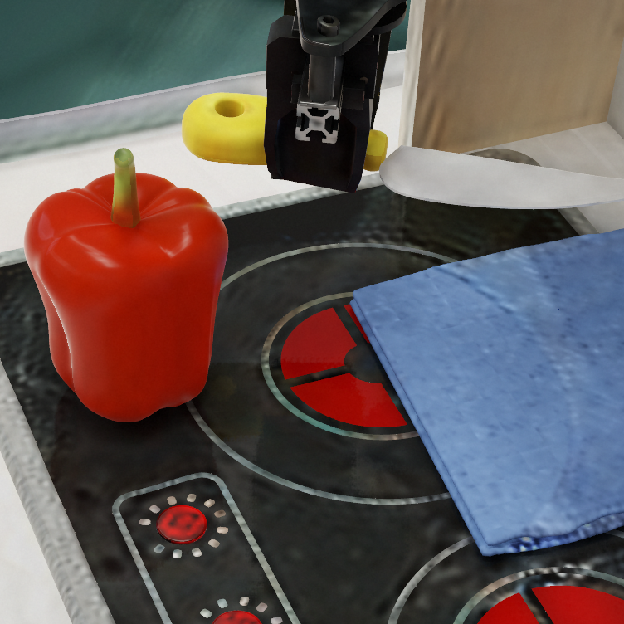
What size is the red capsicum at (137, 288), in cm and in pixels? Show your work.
Real size ≈ 6.1 cm
Opposite edges: (108, 174), (168, 407)
Size in pixels = √((168 − 108)² + (407 − 174)²) = 241 px
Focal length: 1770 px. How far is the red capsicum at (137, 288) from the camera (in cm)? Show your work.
Distance = focal length × real size ÷ size in pixels = 1770 × 6.1 ÷ 241 = 44.8 cm
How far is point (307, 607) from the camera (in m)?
0.42
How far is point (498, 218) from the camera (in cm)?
54.0
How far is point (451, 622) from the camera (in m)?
0.42
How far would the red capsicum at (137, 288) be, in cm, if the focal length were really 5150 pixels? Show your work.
Distance = focal length × real size ÷ size in pixels = 5150 × 6.1 ÷ 241 = 130.4 cm
